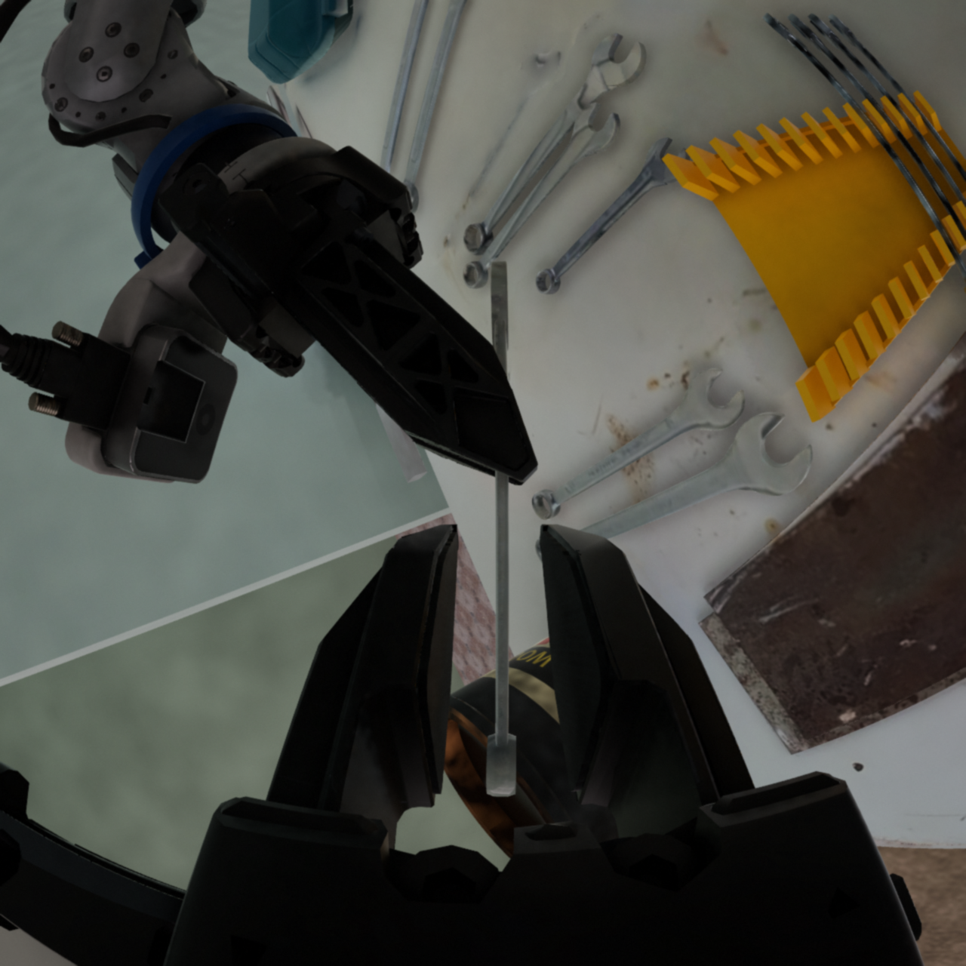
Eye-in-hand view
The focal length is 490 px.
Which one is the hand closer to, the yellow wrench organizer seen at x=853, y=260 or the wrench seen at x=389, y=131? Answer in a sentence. It would be the yellow wrench organizer.
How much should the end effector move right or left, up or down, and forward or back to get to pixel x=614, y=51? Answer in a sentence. The move is 2.3 in to the right, 6.6 in up and 5.9 in forward.
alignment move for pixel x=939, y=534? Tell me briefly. 6.4 in to the right and 0.6 in down, roughly.
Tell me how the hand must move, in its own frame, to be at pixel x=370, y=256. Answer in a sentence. The fingertips will meet pixel x=370, y=256 after a gripper-frame move of 1.3 in to the left, 2.2 in up and 1.6 in forward.
